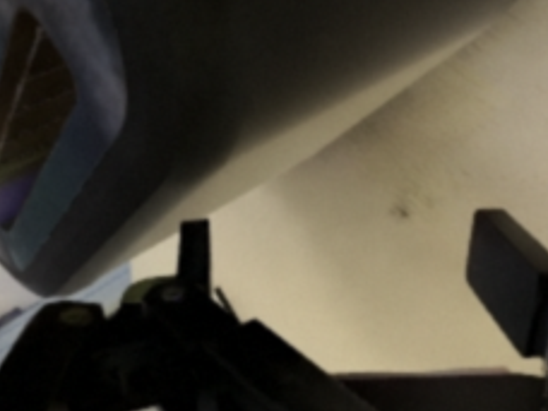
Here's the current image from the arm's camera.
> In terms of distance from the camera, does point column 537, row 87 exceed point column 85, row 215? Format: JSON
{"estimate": true}
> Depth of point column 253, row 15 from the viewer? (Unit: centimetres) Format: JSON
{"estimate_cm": 14.8}
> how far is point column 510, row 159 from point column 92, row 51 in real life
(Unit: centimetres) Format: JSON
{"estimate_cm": 22.0}
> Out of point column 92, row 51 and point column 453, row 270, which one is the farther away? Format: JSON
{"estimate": "point column 453, row 270"}
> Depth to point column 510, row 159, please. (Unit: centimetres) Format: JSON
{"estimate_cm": 30.8}
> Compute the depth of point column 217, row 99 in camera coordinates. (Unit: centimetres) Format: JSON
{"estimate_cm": 14.8}
